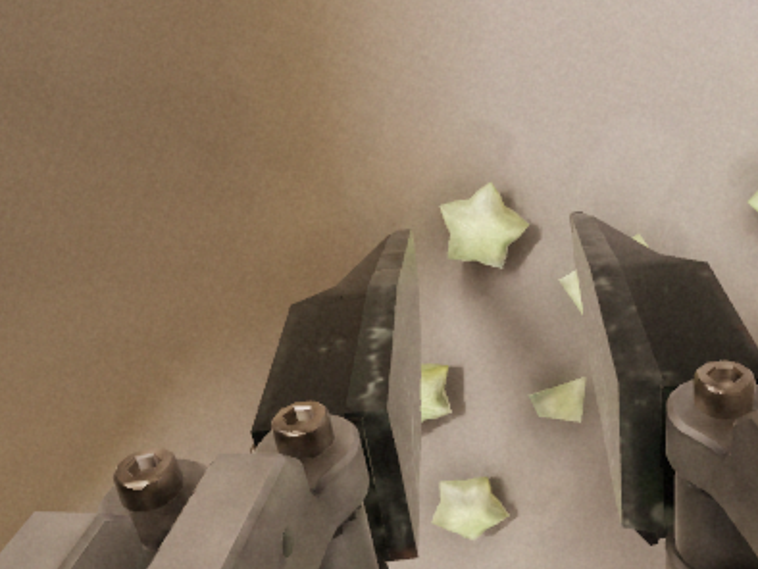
[request] right of the claw: the paper offcut near column 543, row 400?
[reply] Yes.
[request] Vertically, in the tool's frame, how far is it from the tool tip's line to the paper offcut near column 543, row 400 (centimeters)? Answer in a sentence.
[reply] Jog 4.0 cm down.
[request] What is the up/down distance the TCP must travel in the tool frame to align with the point at column 454, row 143 (centimeters)? Tell me briefly.
[reply] A correction of 1.1 cm up.
[request] If the gripper were to line up with the point at column 431, row 387, would it shift left or right? Tell me briefly.
[reply] From what I can see, left.
[request] Up or down from the gripper's aim in the wrist cam: how far to the point at column 33, row 177 (centimeters)? Tell me briefly.
[reply] 0.5 cm up.
[request] What's the left-right separation from the fingertips to the point at column 454, row 143 (centimeters)? Tell me briefly.
[reply] 0.6 cm to the left, roughly.
